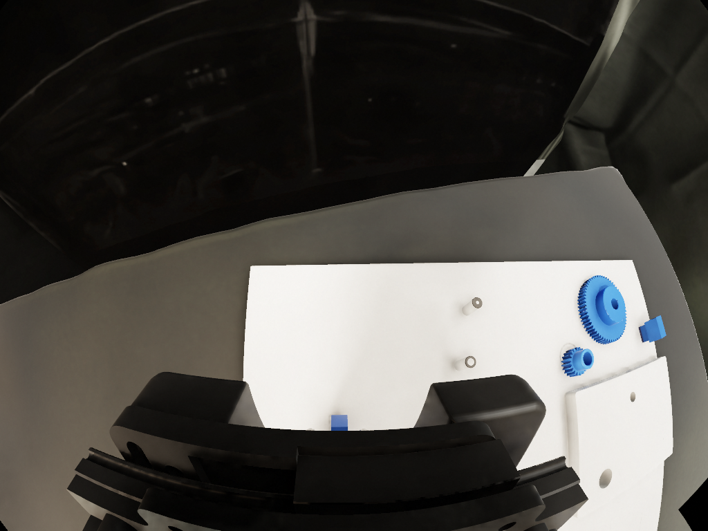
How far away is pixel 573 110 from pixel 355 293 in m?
1.510

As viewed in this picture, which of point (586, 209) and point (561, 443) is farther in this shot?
point (586, 209)

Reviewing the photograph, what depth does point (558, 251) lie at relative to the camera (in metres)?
0.237

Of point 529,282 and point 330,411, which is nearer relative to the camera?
point 330,411

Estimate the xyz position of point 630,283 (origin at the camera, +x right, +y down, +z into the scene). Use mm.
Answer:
(289, 19, 219)

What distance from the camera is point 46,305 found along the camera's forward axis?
0.179 metres

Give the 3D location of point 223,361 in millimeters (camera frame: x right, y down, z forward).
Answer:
(-89, 65, 185)

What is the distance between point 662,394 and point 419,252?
285 mm

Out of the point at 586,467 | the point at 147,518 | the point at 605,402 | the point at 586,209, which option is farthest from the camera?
the point at 586,209

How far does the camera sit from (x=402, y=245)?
22.8 centimetres

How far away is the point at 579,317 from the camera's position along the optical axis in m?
0.202

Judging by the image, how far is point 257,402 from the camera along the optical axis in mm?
169

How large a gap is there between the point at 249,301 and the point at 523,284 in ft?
0.677

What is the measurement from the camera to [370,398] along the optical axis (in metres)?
0.175

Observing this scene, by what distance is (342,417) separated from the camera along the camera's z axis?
0.508 feet

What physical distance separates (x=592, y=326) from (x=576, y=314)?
0.018 meters

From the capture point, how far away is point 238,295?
0.204 m
